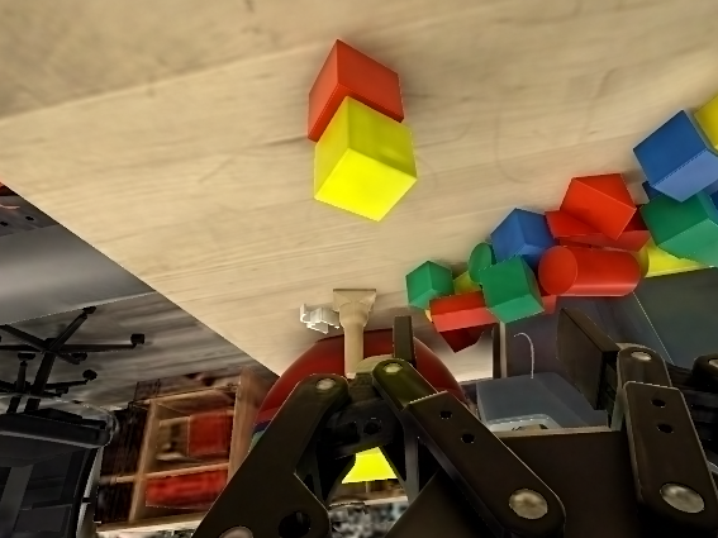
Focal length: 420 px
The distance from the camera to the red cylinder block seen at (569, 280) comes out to 23.4 cm.
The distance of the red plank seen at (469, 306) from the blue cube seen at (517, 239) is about 6.0 cm.
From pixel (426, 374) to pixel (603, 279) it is 15.9 cm.
